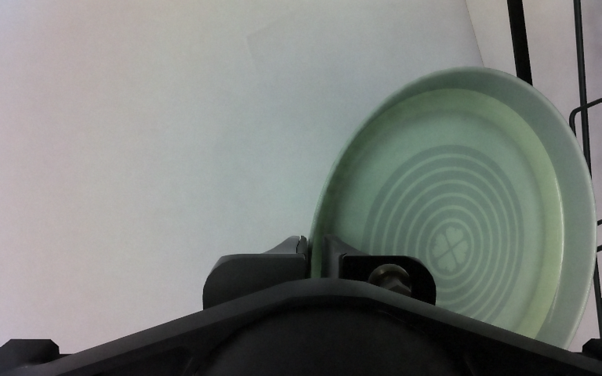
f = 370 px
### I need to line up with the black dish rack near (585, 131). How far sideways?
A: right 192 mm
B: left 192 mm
A: right 192 mm

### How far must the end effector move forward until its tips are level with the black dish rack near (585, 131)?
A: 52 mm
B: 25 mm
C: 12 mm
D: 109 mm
D: 109 mm

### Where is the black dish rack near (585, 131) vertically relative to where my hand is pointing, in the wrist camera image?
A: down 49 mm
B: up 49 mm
B: up 49 mm

